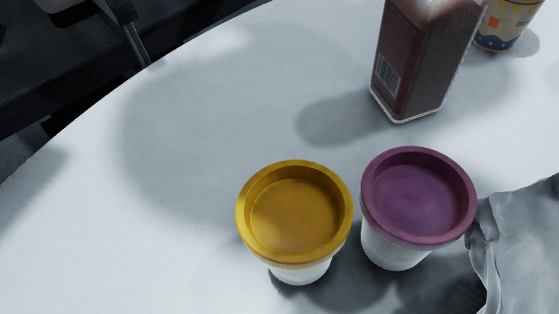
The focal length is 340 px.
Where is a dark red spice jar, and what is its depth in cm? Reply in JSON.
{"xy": [410, 36], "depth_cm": 18.6}
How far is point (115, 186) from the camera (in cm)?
21.6
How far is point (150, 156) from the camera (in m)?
0.228
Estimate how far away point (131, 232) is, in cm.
20.0
